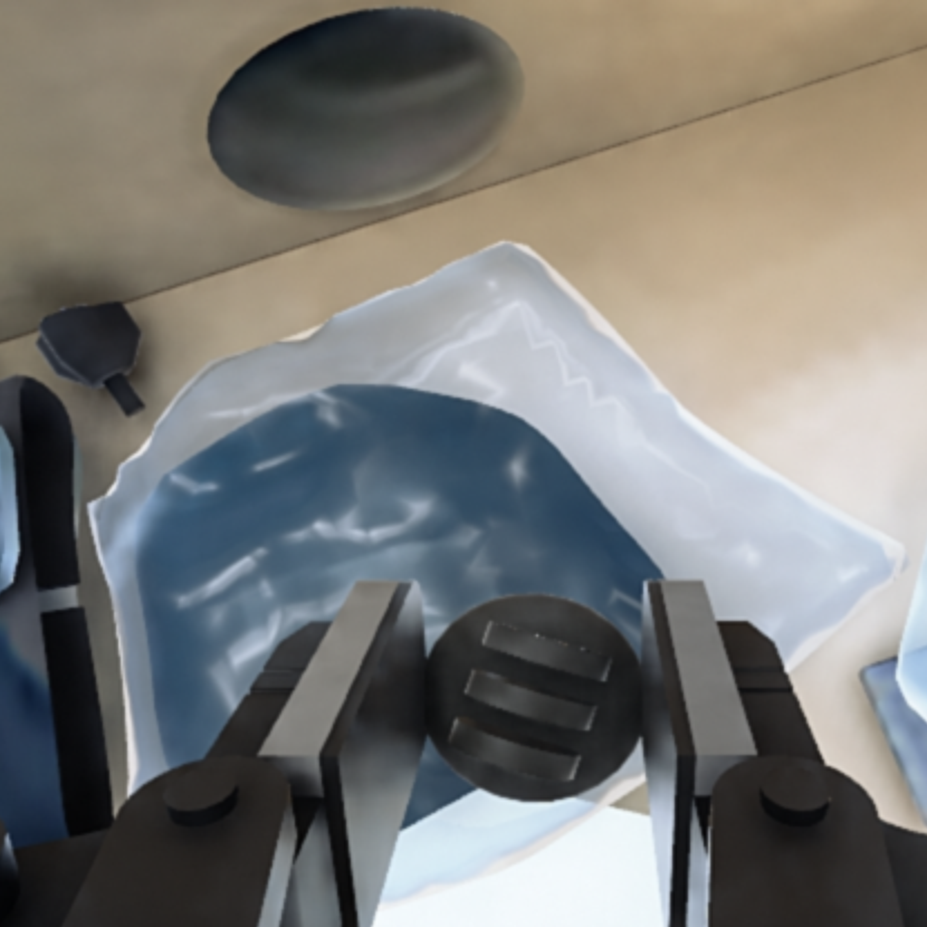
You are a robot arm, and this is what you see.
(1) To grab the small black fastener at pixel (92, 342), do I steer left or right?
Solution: Left.
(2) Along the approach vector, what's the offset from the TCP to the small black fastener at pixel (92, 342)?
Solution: 8.1 centimeters.
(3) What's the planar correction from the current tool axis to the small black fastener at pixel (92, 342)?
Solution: Left 8.7 centimeters, up 2.4 centimeters.
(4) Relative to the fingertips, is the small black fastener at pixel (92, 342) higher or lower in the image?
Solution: Higher.
